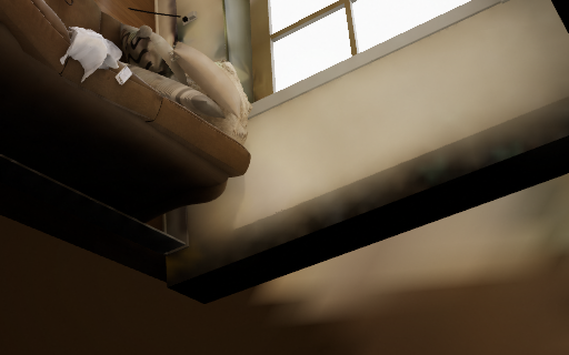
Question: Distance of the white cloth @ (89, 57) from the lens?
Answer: ~3.31 m.

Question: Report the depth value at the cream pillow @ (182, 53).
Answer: ~4.02 m.

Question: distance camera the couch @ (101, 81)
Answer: ~3.43 m.

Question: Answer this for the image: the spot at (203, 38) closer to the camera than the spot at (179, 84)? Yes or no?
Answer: No.

